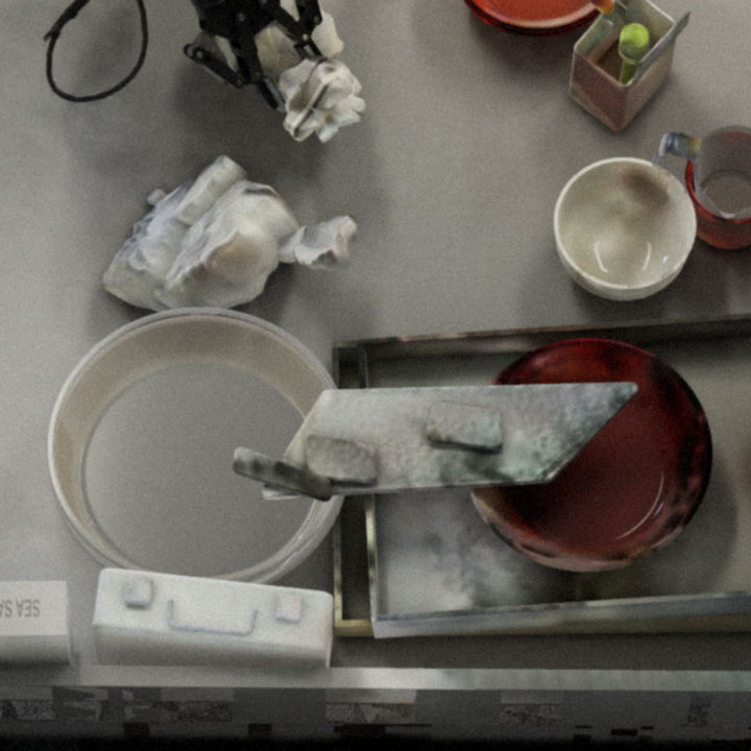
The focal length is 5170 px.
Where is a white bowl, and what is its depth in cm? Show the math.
Location: (614, 202)
Endpoints: (625, 157), (625, 300)
Apparent span = 300 − 157 = 143 px
Physical span ≈ 13.0 cm
Distance from the camera = focal length × physical span / apparent span = 5170 × 13.0 / 143 = 470.0 cm
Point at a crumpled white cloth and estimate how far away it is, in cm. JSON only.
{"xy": [246, 234], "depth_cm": 457.7}
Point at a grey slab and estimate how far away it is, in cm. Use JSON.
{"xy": [391, 435], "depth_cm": 448.3}
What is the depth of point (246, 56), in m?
4.568
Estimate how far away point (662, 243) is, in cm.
465.6
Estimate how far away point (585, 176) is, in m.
4.620
